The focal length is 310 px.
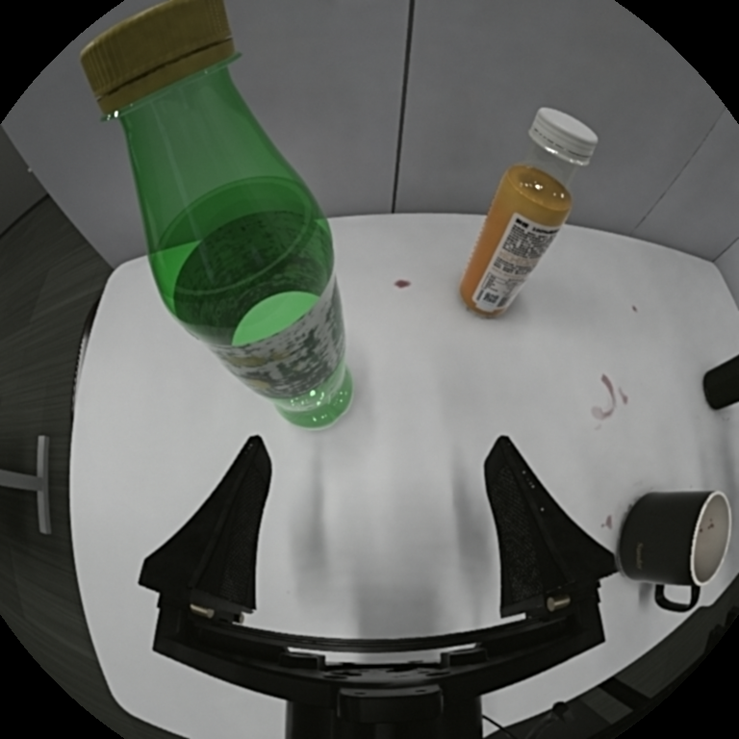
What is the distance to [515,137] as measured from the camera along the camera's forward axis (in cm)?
22.2

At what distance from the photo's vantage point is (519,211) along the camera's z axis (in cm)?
15.8

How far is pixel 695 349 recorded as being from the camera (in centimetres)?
26.7

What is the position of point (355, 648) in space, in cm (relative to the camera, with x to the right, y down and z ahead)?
(-0.4, 8.2, 6.4)

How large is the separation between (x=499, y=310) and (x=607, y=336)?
5.89 inches

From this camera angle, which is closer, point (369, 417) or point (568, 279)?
point (369, 417)

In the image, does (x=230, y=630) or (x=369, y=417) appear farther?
(x=369, y=417)

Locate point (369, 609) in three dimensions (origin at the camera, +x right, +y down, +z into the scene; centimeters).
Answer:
(0.0, 18.5, 18.5)

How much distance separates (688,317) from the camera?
0.287m

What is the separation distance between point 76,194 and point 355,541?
0.460 m

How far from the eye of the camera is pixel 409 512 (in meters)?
0.214

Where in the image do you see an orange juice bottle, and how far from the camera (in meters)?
[513,242], 0.181 meters

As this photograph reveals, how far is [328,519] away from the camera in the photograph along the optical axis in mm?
212

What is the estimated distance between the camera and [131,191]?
220 millimetres

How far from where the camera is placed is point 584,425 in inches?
9.26

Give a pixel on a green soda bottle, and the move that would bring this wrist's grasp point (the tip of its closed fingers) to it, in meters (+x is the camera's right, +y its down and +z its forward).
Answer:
[203,195], offset (-0.039, -0.071, -0.074)

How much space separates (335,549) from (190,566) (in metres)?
0.163

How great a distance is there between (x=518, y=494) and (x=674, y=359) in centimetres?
39.1

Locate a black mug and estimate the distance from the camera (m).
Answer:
(666, 521), 0.145 m

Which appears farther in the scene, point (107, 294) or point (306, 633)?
point (107, 294)
